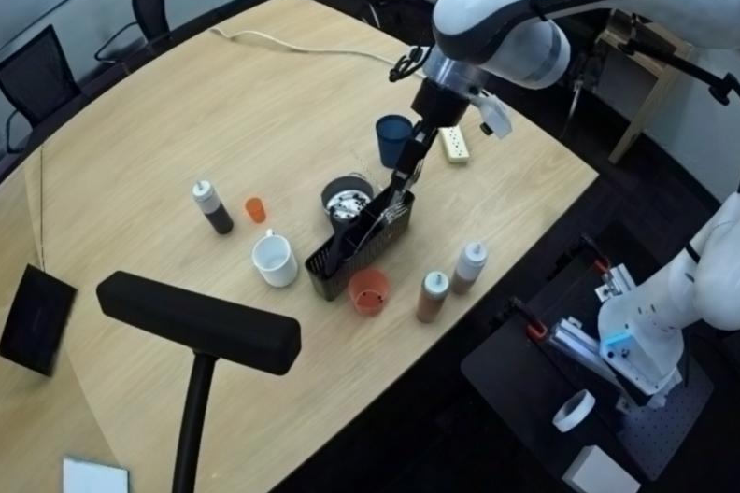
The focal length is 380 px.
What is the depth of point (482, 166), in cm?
93.7
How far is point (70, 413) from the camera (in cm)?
63.0
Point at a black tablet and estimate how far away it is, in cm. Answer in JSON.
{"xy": [26, 335], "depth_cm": 61.2}
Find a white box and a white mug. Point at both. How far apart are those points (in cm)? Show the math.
White box: at (590, 478), depth ≈ 59.9 cm
White mug: at (264, 256), depth ≈ 76.6 cm
Gap in the image plane ≈ 76.8 cm
Depth gap = 76.6 − 59.9 = 16.7 cm
Distance = √(gap in the image plane² + depth gap²) = √(76.8² + 16.7²) = 78.6 cm
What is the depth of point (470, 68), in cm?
43.2
